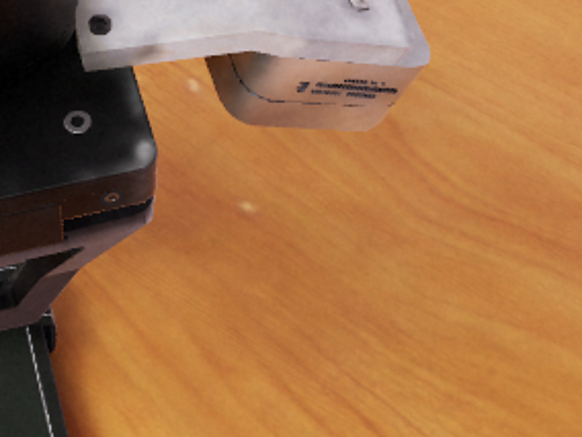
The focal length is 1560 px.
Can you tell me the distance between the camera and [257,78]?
1.045ft

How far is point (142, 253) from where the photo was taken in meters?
0.454

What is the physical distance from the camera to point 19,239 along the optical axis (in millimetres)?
298

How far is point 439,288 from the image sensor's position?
0.462 meters

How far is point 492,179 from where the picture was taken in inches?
19.14

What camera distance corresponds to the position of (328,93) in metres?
0.326

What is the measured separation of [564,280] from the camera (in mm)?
470

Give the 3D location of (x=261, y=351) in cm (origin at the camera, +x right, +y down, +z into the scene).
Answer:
(-0.8, 3.8, 44.2)

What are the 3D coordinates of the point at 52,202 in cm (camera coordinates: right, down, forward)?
(-4.5, -0.3, 29.1)

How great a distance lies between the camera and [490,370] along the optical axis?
1.475 ft

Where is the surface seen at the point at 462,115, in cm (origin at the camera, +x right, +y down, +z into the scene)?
(5.4, -3.3, 49.8)

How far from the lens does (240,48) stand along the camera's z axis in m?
0.305

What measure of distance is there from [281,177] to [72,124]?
0.185 m
